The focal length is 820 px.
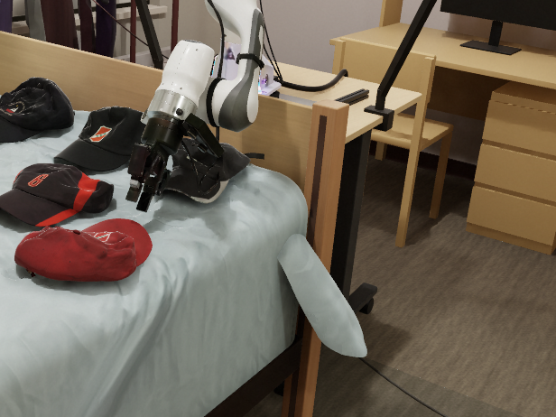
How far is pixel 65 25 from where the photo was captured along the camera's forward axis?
3.243 meters

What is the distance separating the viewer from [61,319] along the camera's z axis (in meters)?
1.292

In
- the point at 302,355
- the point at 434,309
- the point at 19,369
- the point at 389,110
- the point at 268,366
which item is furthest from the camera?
the point at 434,309

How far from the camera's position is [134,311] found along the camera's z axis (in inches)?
55.41

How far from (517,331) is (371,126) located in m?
1.102

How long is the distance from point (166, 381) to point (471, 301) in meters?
1.869

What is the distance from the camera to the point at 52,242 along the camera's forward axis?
1.362 meters

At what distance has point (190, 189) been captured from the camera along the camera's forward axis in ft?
5.666

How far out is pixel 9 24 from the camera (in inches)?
120.31

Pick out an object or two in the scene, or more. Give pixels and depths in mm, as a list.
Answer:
- black cap (7,122): 1995 mm
- red cap (86,261): 1356 mm

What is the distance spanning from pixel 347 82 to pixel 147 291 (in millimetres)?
1488

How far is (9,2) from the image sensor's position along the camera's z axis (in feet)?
9.922

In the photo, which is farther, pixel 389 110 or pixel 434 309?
pixel 434 309

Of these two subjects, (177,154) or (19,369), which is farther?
(177,154)

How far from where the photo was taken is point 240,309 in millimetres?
1722

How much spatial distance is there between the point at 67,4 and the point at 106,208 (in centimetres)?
179.3

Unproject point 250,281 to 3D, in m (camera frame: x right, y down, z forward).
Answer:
(-0.058, 0.152, 1.726)

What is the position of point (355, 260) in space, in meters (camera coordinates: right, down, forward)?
(0.320, 0.215, 3.404)
